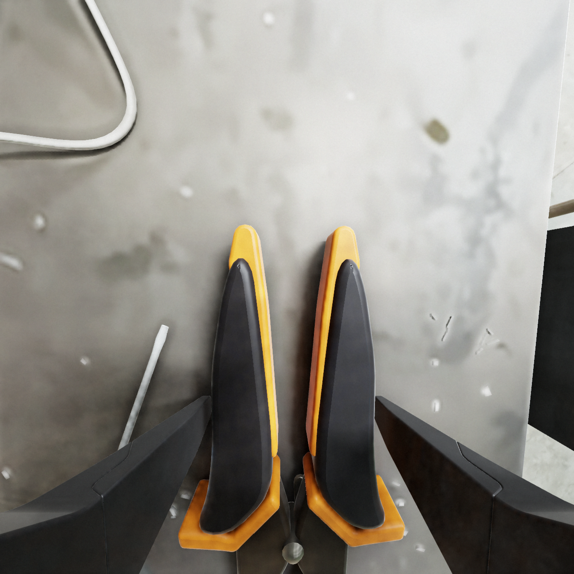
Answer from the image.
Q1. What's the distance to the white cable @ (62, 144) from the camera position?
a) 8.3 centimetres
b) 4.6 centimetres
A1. a

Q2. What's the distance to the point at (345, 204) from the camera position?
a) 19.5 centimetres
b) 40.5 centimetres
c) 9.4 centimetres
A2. c

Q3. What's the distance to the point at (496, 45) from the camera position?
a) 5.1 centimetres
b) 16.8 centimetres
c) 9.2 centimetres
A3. c

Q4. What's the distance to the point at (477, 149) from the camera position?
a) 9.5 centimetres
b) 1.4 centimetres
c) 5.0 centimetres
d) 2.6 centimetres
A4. a

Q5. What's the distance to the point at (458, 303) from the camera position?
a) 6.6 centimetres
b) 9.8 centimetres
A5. b

